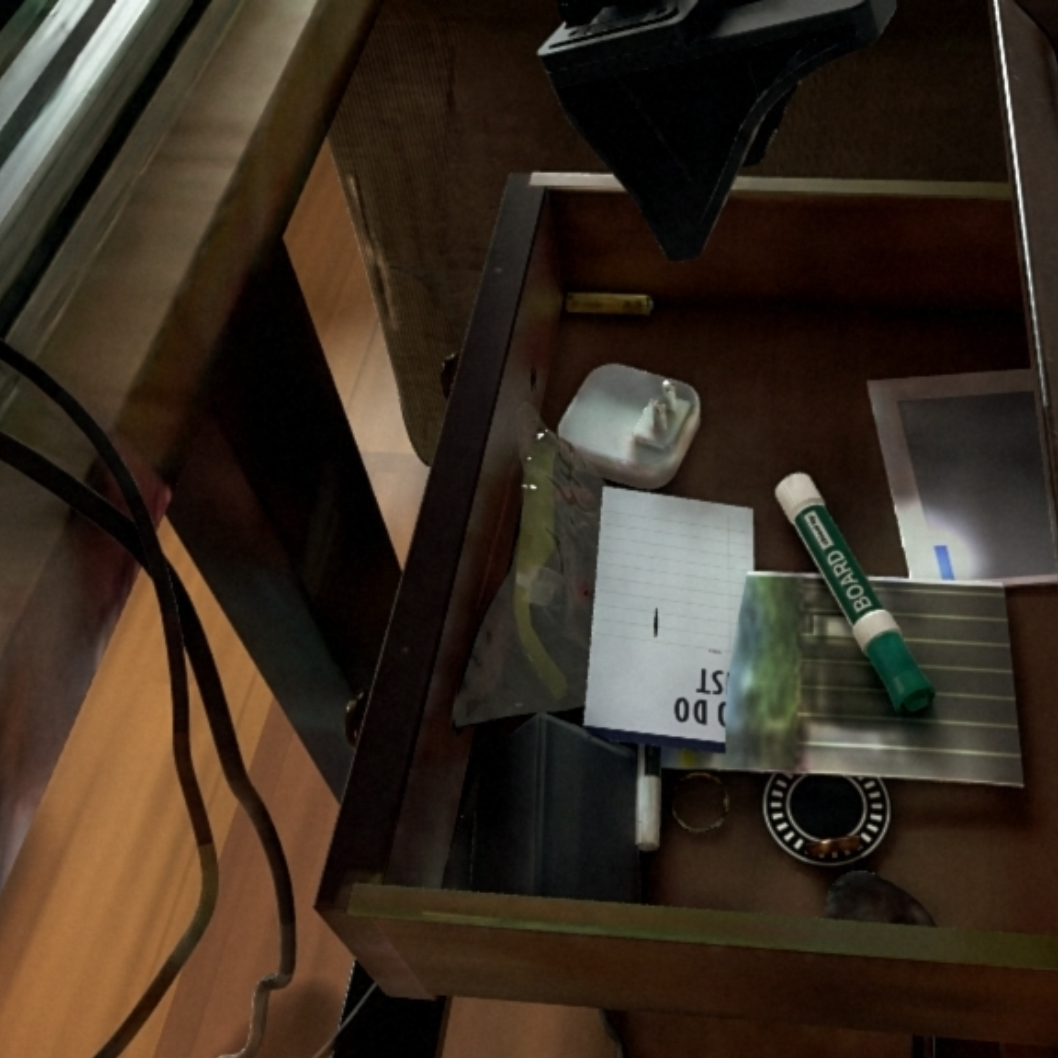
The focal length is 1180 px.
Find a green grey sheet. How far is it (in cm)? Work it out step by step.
Pixel: (777, 682)
Edges: (725, 716), (1017, 729)
Size in pixels = √((1017 − 725)² + (729 − 716)²) = 292 px
Physical size ≈ 11.6 cm
Distance = focal length × physical size ÷ size in pixels = 1180 × 11.6 ÷ 292 = 46.9 cm
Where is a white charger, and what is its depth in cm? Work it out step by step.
Pixel: (616, 401)
Edges: (576, 396), (685, 451)
Size in pixels = √((685 − 576)² + (451 − 396)²) = 122 px
Physical size ≈ 6.0 cm
Distance = focal length × physical size ÷ size in pixels = 1180 × 6.0 ÷ 122 = 58.0 cm
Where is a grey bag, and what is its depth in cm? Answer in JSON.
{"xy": [513, 647], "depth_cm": 47.0}
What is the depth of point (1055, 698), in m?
0.486
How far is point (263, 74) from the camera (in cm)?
47.5
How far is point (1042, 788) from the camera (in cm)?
46.4
